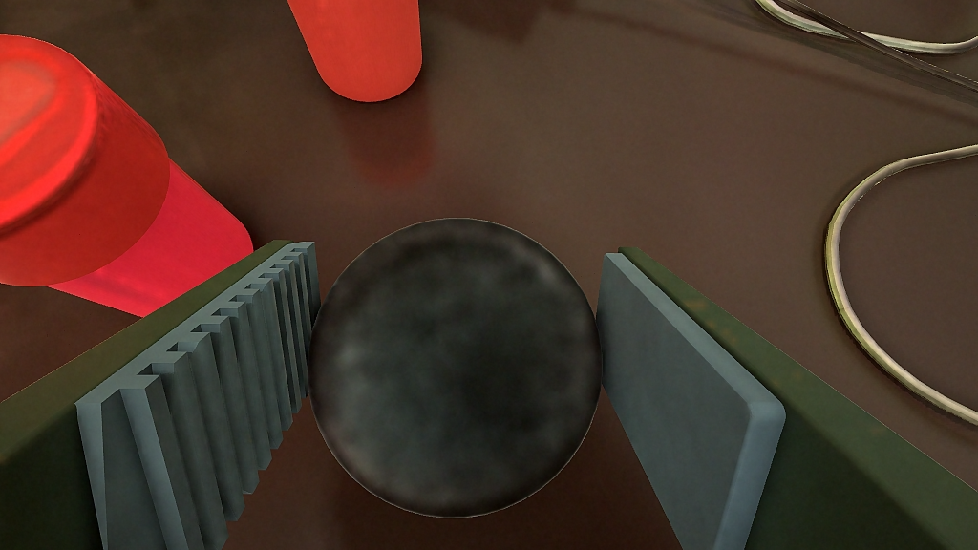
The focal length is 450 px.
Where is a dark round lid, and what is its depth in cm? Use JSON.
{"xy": [477, 422], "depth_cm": 7.5}
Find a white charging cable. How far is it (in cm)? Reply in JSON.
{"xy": [886, 362], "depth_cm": 16.6}
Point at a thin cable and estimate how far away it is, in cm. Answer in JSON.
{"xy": [952, 76], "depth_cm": 20.4}
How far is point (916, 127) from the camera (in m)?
0.207
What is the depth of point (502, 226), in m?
0.082
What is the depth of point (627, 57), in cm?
20.9
